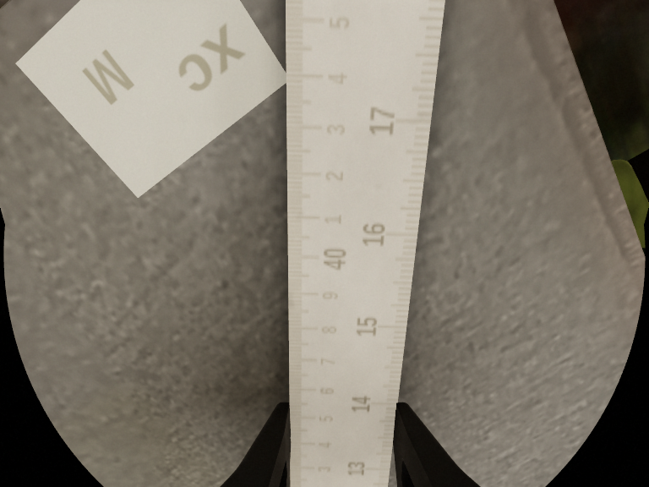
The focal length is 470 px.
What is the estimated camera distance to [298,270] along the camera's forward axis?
0.364 ft

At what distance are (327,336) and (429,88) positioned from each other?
2.51 inches

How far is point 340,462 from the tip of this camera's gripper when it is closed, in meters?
0.016

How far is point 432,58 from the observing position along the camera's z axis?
9.1cm

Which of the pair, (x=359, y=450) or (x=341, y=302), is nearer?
(x=341, y=302)

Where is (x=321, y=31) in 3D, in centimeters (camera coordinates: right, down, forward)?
(-0.1, -4.0, 8.9)

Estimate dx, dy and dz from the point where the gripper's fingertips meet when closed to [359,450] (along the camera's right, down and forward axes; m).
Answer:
(0.005, 0.010, 0.003)

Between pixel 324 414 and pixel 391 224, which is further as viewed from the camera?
pixel 324 414

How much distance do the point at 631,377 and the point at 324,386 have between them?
117 mm

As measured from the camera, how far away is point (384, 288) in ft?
0.371

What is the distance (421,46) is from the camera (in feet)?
0.296

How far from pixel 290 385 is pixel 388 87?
0.080 metres

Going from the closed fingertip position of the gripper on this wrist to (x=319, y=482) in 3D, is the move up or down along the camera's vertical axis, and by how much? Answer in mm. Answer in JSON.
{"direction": "down", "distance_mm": 23}

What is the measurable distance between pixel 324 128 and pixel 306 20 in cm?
2.0

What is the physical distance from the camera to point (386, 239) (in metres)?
0.108

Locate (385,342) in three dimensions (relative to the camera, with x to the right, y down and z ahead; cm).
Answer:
(1.6, 2.5, 12.0)

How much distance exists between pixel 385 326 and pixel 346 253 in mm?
23

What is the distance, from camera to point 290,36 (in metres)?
0.090

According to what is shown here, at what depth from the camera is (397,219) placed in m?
0.105

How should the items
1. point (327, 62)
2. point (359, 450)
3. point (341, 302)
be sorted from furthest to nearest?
point (359, 450) > point (341, 302) > point (327, 62)

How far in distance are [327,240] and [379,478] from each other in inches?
3.16

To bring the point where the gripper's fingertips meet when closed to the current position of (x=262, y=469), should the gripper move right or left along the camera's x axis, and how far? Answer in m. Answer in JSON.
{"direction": "left", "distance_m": 0.018}

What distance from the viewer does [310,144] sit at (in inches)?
3.87

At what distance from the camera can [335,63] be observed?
9.2 cm

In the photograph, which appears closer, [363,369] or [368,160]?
[368,160]

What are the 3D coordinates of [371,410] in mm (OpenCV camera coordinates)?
(13, 46, 129)

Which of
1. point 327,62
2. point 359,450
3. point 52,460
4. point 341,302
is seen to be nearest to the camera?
point 52,460
